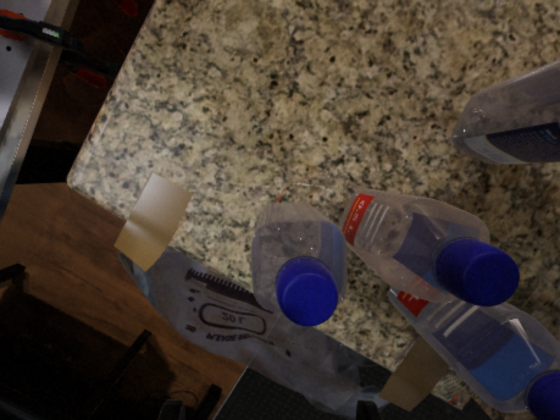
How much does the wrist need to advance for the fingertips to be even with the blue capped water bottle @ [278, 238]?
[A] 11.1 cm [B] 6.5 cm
B
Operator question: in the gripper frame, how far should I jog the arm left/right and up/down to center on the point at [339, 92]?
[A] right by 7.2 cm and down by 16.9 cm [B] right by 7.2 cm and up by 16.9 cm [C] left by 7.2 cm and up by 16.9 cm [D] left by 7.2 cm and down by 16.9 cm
B
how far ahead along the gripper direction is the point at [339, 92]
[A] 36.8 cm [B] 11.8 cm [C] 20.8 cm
C
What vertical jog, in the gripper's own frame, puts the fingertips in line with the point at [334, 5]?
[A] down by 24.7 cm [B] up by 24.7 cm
B
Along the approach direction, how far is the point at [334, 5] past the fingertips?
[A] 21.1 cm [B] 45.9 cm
A
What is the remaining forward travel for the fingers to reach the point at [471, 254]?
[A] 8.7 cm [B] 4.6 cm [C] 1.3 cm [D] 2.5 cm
D
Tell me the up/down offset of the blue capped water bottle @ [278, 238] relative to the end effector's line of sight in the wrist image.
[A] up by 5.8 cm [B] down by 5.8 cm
A
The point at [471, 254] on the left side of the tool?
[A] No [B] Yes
A
